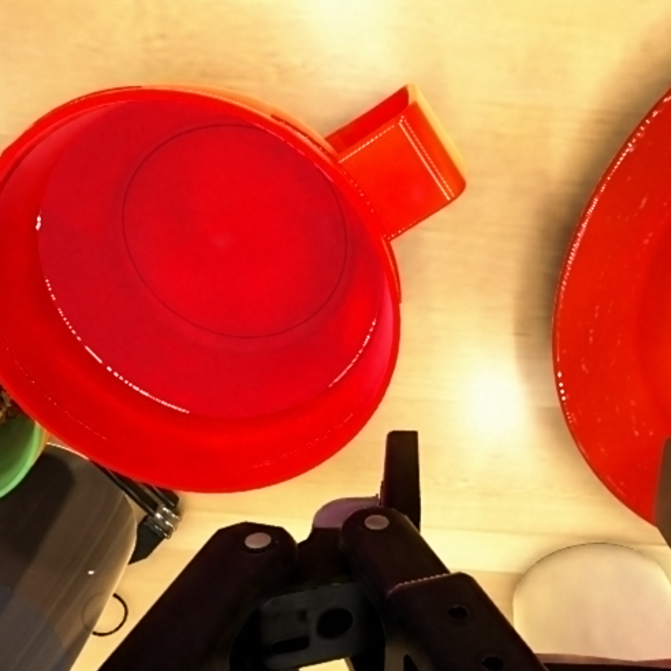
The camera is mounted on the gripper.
Q1. The red container at (166, 325) and point (2, 204): which is further from the camera?
A1. red container at (166, 325)

Q2. How far is it from the red container at (166, 325) over to point (658, 306), in cm? Leave out the unit.
A2. 19.8

Q3. What's the 3D distance point (2, 204) to point (230, 615), in cm? Leave out the unit.
A3. 18.5

Q4. Along the viewing direction, how far away is point (25, 405), in cm? Leave out the unit.
A4. 25.6

Q5. What depth does the camera see point (596, 256) at, in cm? Leave out the unit.
A5. 27.1

